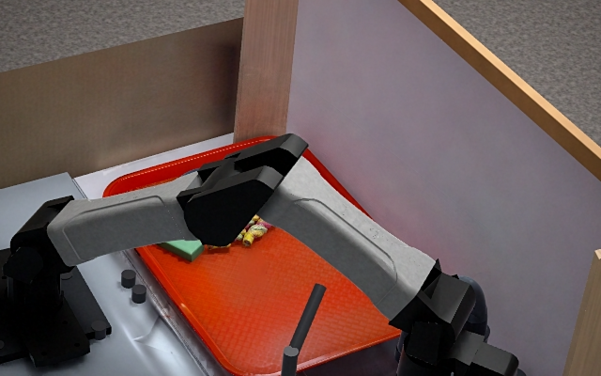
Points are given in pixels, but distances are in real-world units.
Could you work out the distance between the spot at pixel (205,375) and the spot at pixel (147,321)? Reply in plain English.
The estimated distance from the spot at pixel (147,321) to the spot at pixel (205,375) is 0.11 metres.
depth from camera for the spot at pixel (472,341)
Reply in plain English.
The estimated depth of the spot at pixel (472,341) from the camera is 1.81 metres.
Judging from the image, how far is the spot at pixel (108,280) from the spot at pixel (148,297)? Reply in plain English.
The actual distance between the spot at pixel (108,280) and the spot at pixel (148,297) is close to 0.06 metres.
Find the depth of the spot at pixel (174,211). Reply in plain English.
The photo places the spot at pixel (174,211) at a depth of 1.82 metres.
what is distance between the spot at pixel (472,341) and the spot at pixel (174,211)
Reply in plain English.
Straight-line distance, the spot at pixel (472,341) to the spot at pixel (174,211): 0.34 metres.
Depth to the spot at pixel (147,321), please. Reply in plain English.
The depth of the spot at pixel (147,321) is 2.06 metres.
